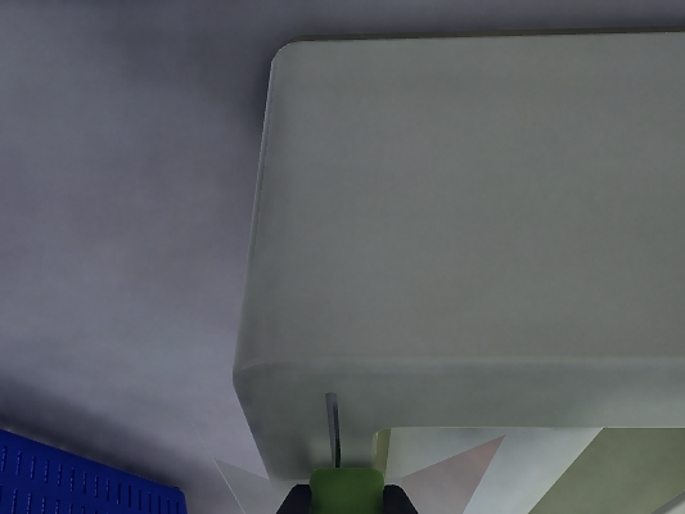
The estimated depth of the spot at (482, 257) from the camera is 80 mm.
The camera sees the spot at (381, 258) at a depth of 80 mm.
The nearer to the camera, of the spot at (315, 411) and the spot at (513, 451), is the spot at (315, 411).
Between the spot at (127, 166) and the spot at (582, 204), the lens is nearest to the spot at (582, 204).
The spot at (650, 323) lies at roughly 74 mm from the camera.
